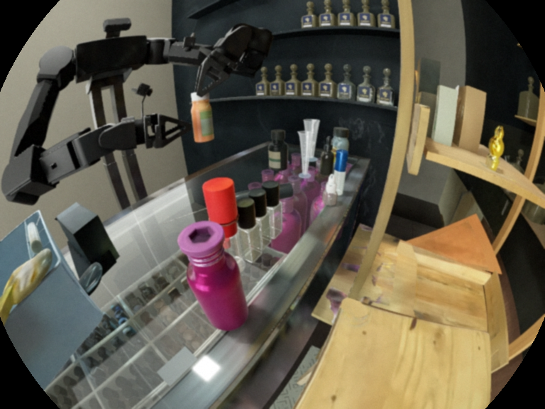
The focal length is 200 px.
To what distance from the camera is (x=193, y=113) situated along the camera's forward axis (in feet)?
1.333

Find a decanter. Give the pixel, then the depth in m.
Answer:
(292,88), 0.915 m

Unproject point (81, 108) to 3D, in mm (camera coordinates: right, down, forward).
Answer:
(-1399, -703, 892)

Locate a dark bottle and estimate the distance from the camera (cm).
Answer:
(281,158), 52.0 cm

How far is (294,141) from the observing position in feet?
3.889

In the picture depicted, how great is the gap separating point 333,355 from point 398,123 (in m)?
0.370

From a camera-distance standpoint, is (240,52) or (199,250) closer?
(199,250)

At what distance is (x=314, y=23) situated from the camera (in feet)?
2.258

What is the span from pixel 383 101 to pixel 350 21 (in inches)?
16.22

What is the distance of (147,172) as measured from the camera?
5.242ft

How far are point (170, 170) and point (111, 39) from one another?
1.553 metres

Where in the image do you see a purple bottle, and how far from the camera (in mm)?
(219,269), 147 mm

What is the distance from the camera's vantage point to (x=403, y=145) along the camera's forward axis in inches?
11.66

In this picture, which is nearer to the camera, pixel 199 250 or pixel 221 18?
pixel 199 250

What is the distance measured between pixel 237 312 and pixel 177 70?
198.9 cm

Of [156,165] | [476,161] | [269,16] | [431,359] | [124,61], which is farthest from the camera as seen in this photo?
[156,165]

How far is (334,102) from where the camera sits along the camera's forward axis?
93.9cm

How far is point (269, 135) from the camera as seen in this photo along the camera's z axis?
1259 mm

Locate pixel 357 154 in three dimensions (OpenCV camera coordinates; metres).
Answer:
(0.456, -0.269, 1.007)

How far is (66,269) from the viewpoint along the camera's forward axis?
0.127 meters
